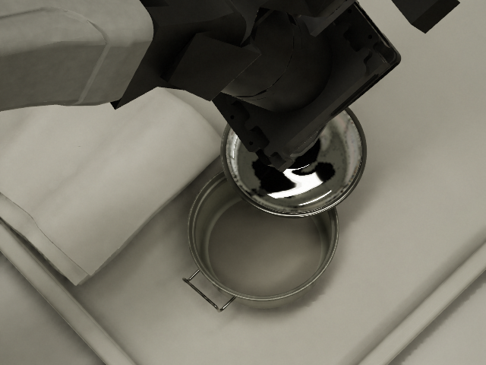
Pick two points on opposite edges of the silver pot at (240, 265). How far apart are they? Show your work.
True span ~ 9.4 cm
Edge pixels: (186, 229), (322, 274)
Span in pixels = sqrt((322 - 186)**2 + (274 - 229)**2) = 143 px
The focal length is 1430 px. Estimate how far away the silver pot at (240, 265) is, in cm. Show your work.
Depth = focal length * true span / span in pixels = 1430 * 9.4 / 143 = 94.0 cm
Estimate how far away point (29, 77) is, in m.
0.61
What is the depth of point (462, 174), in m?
0.98
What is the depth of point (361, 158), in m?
0.93
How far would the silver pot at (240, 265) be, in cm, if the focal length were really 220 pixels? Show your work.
Depth = focal length * true span / span in pixels = 220 * 9.4 / 143 = 14.5 cm
